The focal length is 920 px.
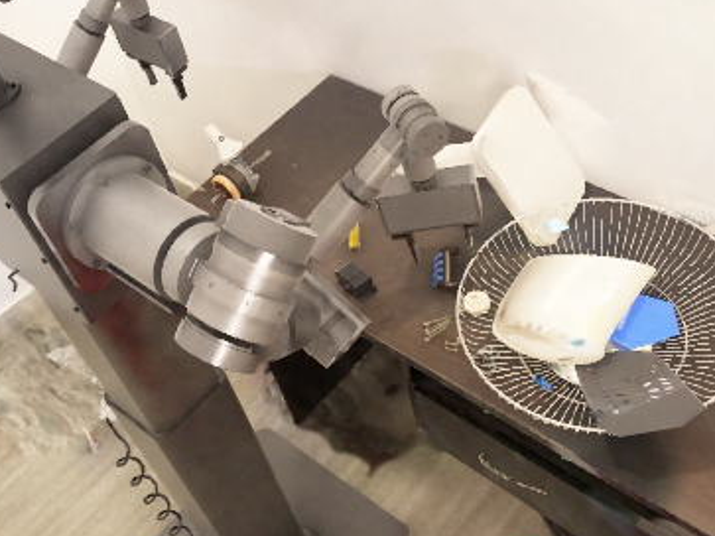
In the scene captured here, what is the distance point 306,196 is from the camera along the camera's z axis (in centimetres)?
169.8

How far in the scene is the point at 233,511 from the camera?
5.712 feet

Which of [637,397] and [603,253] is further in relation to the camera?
[603,253]

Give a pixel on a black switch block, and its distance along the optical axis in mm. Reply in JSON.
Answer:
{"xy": [444, 270], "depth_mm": 1505}

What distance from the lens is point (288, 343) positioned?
1.12 meters

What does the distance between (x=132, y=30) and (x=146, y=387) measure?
2.337 ft

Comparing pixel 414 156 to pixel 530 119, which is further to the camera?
pixel 530 119

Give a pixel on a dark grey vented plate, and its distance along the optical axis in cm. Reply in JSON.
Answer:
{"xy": [649, 393], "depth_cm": 123.2}

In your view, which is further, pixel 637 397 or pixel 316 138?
pixel 316 138

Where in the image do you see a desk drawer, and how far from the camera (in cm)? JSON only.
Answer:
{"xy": [495, 460], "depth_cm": 159.7}

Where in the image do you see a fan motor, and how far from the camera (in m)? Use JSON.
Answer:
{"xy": [239, 178], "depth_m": 1.661}

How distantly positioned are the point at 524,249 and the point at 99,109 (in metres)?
0.71

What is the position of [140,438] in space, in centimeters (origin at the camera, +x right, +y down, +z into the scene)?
(-36.8, 28.9, 157.6)

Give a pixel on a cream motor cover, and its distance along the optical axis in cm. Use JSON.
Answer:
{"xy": [562, 314], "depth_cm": 131.6}

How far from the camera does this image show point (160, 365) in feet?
4.64

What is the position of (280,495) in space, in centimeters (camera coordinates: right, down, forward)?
(-15.4, 45.7, 185.5)

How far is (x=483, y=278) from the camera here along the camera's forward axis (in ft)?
4.93

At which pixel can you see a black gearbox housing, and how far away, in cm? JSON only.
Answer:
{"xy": [349, 272], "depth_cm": 152.0}

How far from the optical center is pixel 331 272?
1567mm

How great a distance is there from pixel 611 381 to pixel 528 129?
447 millimetres

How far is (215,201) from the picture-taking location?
1728mm

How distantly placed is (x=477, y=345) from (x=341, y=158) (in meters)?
0.51

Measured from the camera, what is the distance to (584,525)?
1.53 meters
